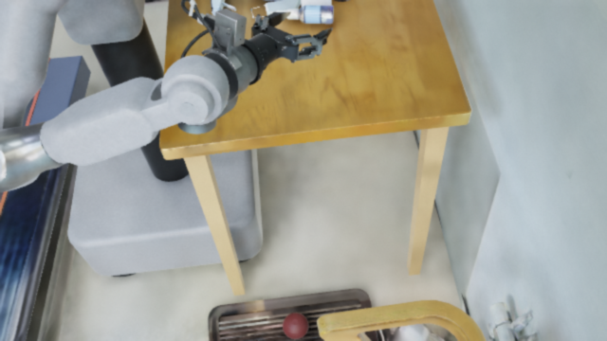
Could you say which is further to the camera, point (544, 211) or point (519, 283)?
point (519, 283)

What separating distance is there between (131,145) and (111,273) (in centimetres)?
96.5

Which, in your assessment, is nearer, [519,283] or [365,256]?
[519,283]

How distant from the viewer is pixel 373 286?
1.675 meters

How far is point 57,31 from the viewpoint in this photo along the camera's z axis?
2410 mm

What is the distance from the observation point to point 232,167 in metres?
1.642

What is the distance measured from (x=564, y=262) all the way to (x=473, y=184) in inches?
18.52

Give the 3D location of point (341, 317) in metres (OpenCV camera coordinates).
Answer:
(0.061, 0.234, 0.905)

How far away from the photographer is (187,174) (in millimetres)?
1633

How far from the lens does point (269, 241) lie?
5.844 feet

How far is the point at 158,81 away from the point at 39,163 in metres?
0.222

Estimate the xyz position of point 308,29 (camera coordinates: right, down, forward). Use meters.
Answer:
(0.011, -0.303, 1.225)

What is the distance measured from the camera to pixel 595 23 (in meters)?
0.780

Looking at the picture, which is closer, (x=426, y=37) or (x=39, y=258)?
(x=426, y=37)

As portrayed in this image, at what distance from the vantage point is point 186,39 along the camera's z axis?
1236mm

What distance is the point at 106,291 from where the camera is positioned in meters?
1.716

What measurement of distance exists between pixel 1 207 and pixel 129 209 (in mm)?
374

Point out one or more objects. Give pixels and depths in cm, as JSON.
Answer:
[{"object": "wooden chair", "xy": [452, 318], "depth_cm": 89.7}, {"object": "small dark red sphere", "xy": [290, 323], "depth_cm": 154.4}]
